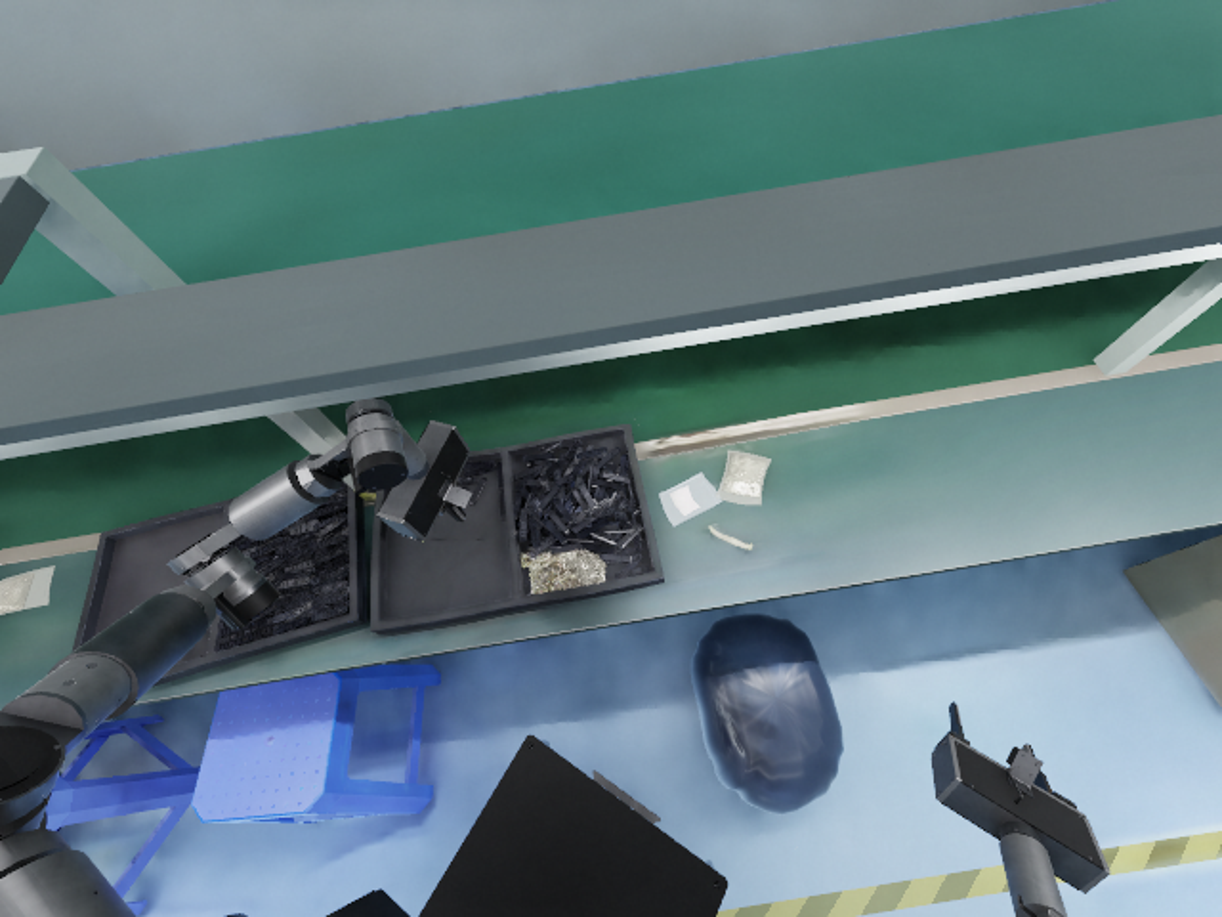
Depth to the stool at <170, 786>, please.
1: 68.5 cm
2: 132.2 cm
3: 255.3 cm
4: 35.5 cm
2

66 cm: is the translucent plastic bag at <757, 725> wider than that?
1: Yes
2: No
2

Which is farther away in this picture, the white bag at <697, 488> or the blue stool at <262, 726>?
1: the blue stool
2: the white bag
1

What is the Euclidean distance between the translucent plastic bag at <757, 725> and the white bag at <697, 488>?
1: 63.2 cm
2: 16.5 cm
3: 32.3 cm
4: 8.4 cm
1

